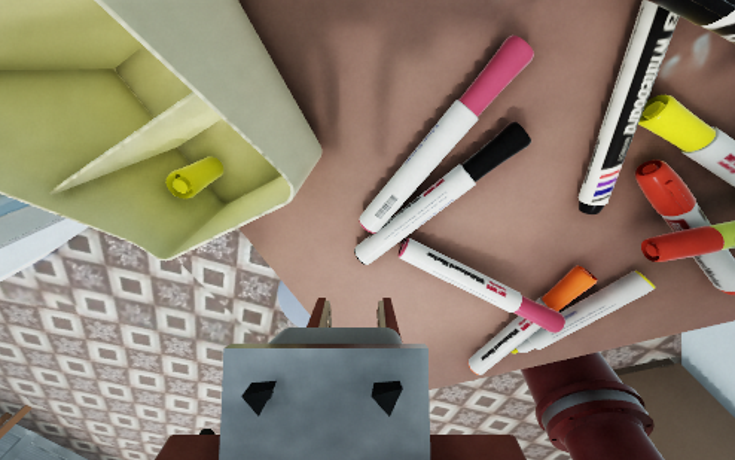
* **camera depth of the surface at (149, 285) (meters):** 1.307
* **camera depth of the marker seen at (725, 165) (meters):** 0.158
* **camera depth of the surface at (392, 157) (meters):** 0.181
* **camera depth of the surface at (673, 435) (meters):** 1.133
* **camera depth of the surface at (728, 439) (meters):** 1.060
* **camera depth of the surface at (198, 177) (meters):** 0.162
